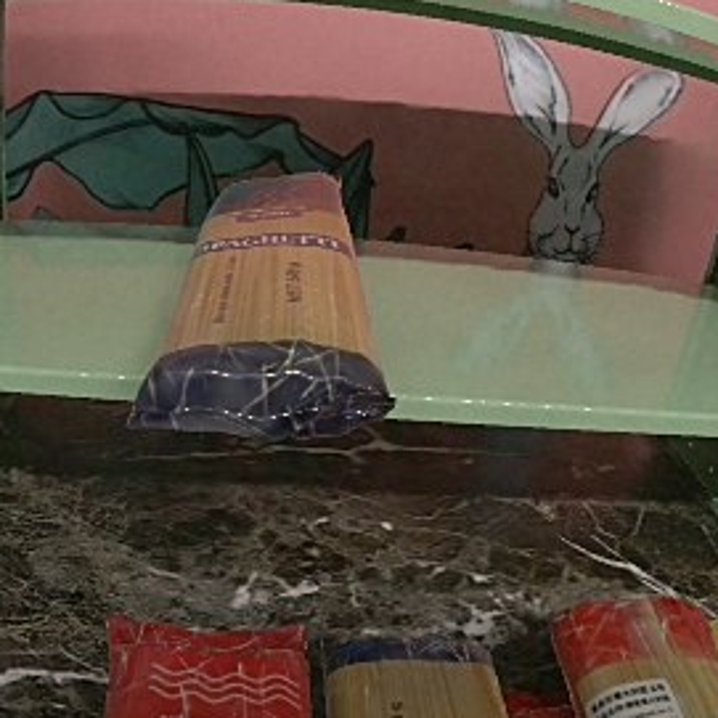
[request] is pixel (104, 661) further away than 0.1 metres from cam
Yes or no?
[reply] Yes.
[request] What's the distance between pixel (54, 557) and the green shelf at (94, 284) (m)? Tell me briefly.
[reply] About 0.137 metres apart.
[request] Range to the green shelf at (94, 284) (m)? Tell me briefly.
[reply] Depth: 0.299 metres.
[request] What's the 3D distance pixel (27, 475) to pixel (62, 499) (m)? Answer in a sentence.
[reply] I'd say 0.032 metres.
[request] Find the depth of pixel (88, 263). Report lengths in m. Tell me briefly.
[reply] Estimated at 0.324 metres.
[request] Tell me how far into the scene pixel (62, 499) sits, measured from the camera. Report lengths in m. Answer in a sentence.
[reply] The depth is 0.346 metres.
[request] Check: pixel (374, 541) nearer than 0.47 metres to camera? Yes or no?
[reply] Yes.
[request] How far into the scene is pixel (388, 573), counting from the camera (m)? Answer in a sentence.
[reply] Its depth is about 0.339 metres.
